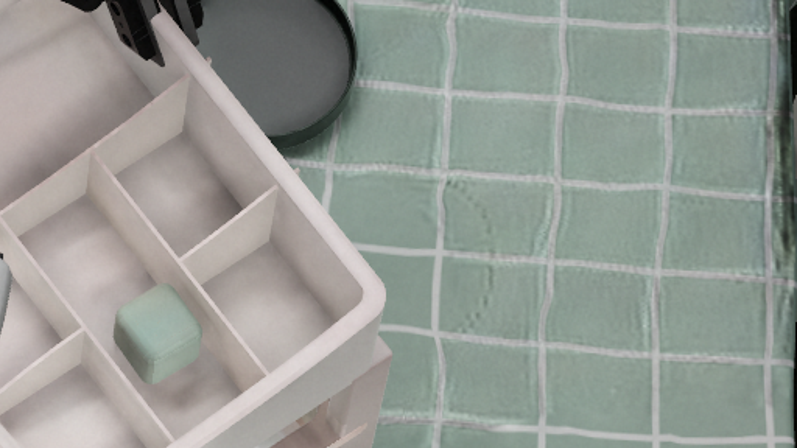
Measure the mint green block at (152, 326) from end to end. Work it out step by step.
True size: about 3.5 cm
Endpoints: (133, 298), (181, 368)
Size in the image = sqrt((181 - 133)^2 + (368 - 298)^2) = 85 px
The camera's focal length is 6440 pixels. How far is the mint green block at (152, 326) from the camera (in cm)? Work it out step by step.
Depth = focal length * true size / size in the image = 6440 * 3.5 / 85 = 265.2 cm
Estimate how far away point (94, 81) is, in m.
2.561
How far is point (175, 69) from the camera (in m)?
2.517
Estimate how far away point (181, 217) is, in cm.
254.0
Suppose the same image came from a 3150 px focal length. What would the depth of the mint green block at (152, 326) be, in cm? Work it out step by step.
Depth = focal length * true size / size in the image = 3150 * 3.5 / 85 = 129.7 cm
